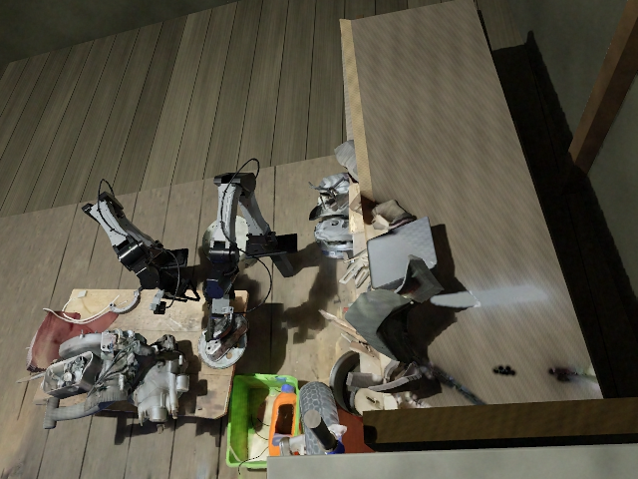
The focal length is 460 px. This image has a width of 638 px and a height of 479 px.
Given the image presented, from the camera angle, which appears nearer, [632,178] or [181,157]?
[632,178]

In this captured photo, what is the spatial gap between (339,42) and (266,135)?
745mm

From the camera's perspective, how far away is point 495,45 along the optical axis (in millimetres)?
2383

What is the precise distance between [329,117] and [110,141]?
4.475 ft

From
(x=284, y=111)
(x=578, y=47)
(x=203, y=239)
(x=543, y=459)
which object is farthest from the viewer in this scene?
(x=284, y=111)

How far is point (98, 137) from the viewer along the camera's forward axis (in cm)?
283.7

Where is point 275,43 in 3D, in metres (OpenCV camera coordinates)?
(-0.267, -1.205, 2.844)

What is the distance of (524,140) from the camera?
2067 mm

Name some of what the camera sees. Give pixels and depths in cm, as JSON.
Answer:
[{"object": "grey scooter engine", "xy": [136, 372], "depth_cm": 145.9}, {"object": "grey-beige rag", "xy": [394, 210], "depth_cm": 133.0}, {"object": "scooter wheel", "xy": [317, 414], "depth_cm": 79.9}, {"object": "round plate", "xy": [238, 353], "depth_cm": 162.5}]

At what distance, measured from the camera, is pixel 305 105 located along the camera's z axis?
2520 mm

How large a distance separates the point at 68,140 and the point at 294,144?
153.2cm

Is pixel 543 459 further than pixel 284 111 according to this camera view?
No

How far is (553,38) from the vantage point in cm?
194.5

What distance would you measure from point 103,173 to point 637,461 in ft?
8.917

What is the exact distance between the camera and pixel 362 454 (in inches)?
30.05

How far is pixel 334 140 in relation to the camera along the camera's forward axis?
2348 mm

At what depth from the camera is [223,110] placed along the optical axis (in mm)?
2668

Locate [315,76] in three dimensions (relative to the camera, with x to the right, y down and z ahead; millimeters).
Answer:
(-20, -921, 2612)
